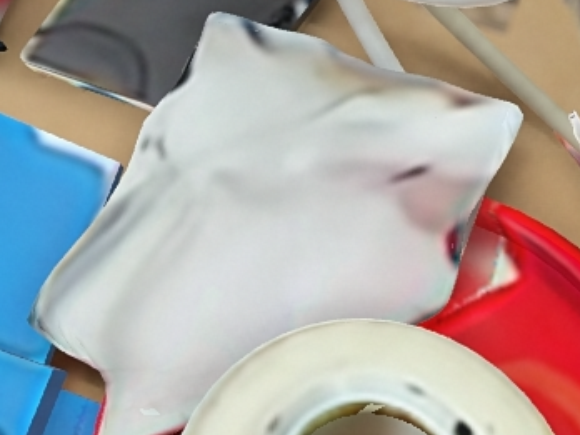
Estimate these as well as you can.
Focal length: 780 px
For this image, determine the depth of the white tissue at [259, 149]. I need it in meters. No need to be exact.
0.13 meters.
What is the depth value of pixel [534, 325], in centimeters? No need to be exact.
14 centimeters.
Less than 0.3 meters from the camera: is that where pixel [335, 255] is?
Yes.
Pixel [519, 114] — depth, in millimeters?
138 millimeters.
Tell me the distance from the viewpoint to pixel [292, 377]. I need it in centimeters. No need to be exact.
11 centimeters.
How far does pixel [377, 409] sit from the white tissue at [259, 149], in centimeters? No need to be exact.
5 centimeters.
